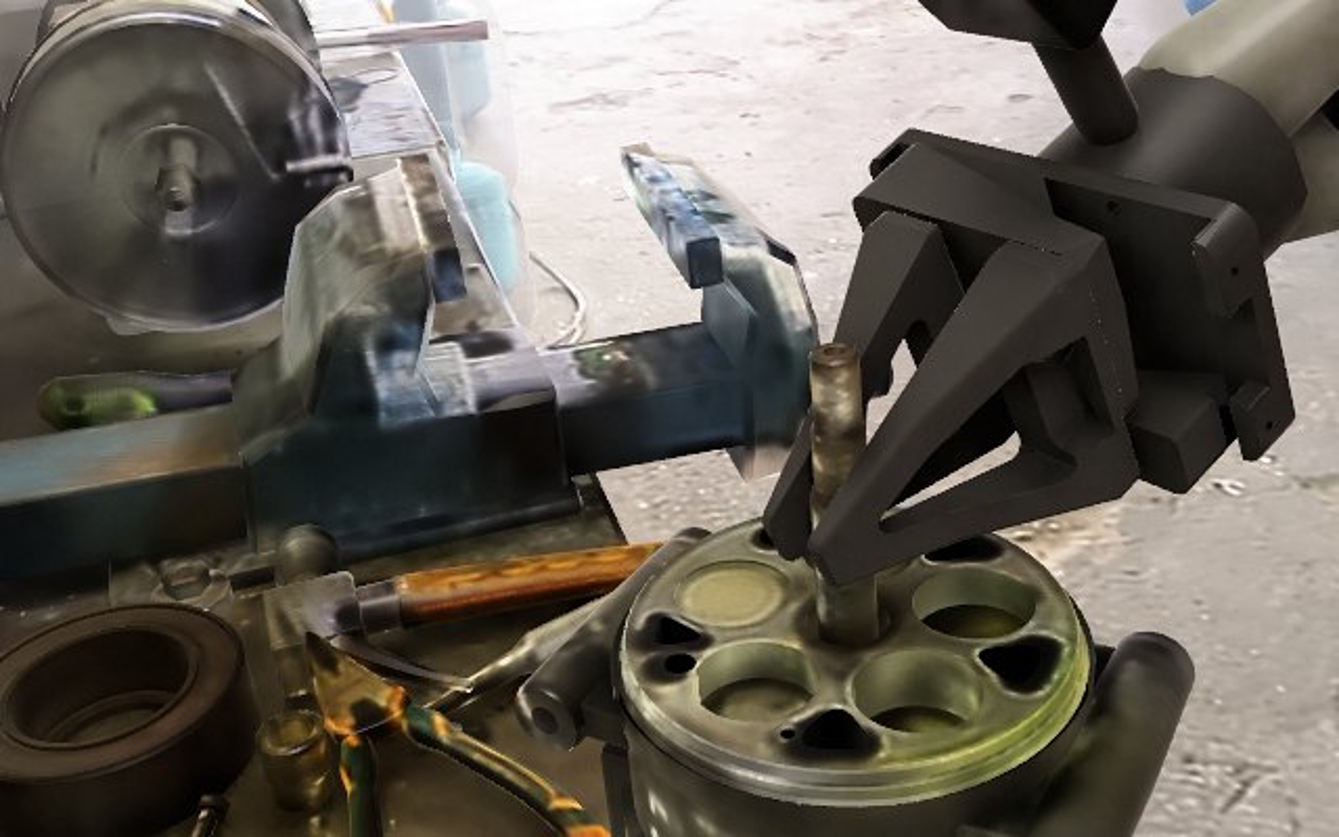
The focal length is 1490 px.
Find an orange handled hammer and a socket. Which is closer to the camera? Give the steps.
Orange handled hammer: at (350, 616), depth ≈ 57.6 cm
Socket: at (300, 748), depth ≈ 51.0 cm
Depths: 51.0 < 57.6
Answer: socket
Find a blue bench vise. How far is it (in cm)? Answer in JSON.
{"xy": [348, 444], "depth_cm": 64.8}
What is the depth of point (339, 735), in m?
0.520
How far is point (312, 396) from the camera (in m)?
0.634
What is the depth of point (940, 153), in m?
0.357
